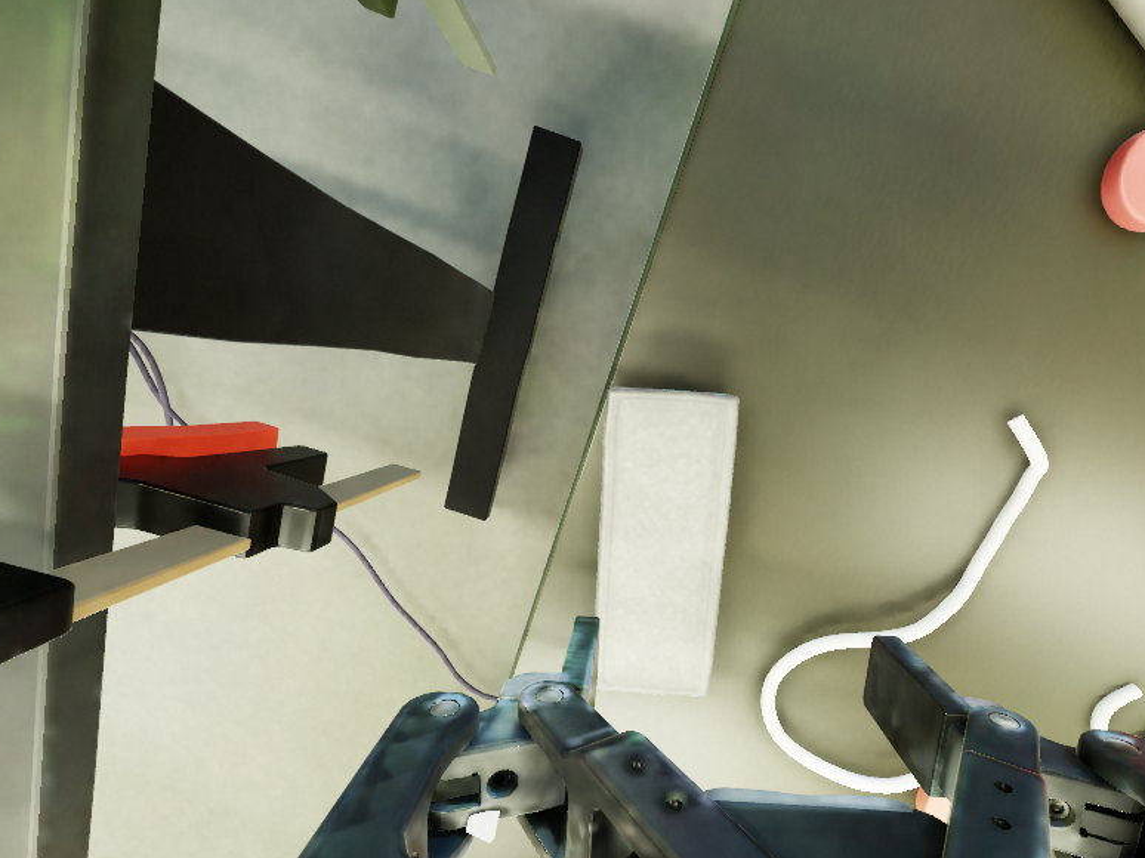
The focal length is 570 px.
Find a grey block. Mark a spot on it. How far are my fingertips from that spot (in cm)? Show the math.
Where the fingertips would meet: at (728, 645), depth ≈ 16.6 cm
Grey block: at (653, 480), depth ≈ 22.0 cm
Ahead = object depth - fingertip depth = 22.0 - 16.6 = 5.4 cm
Right of the fingertips ≈ -2.1 cm
Down from the fingertips ≈ -4.9 cm
Distance = √(ahead² + right² + down²) = √(5.4² + (-2.1)² + (-4.9)²) = 7.6 cm
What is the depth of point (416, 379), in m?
0.96
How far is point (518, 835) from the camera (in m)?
0.29
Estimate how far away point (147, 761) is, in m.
1.12
